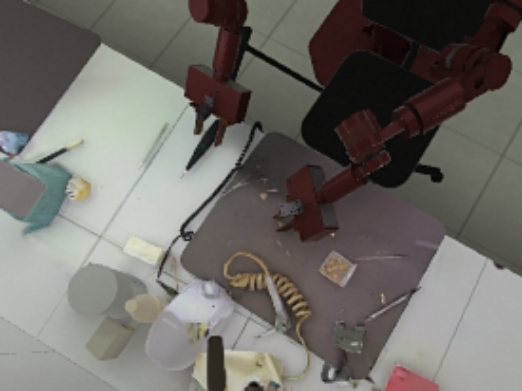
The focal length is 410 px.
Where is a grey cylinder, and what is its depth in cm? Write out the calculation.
Position in the image: (114, 291)
Opposite edges: (105, 316), (109, 267)
Span in the image = √((109 - 105)² + (316 - 267)²) = 49 px
Real span ≈ 9.2 cm
Distance from the camera = focal length × real span / span in the image = 410 × 9.2 / 49 = 77.0 cm
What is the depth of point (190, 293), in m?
0.84
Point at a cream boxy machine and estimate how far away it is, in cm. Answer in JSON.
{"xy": [251, 369], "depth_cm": 80.2}
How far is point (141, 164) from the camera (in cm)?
99.4
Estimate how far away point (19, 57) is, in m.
1.10
